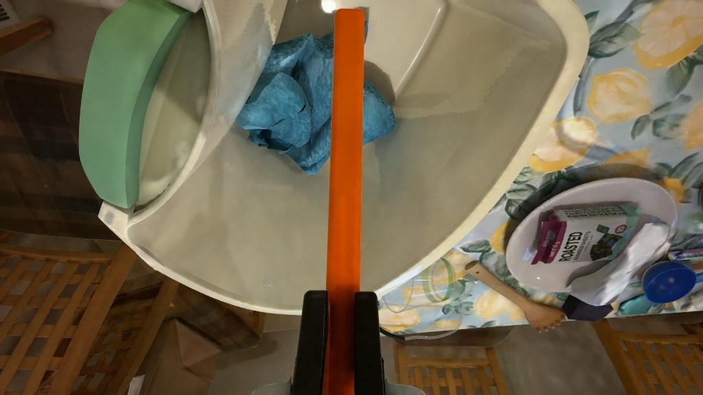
Along the viewing direction, how far away is the chair at (685, 317) (cm)?
Answer:
118.4 cm.
how far away is the seaweed snack package at (599, 228) from the camera in this shot
[cm]
Answer:
48.7 cm.
Is the spot at pixel (279, 186) or the spot at pixel (29, 79) the nearer one?
Answer:
The spot at pixel (279, 186).
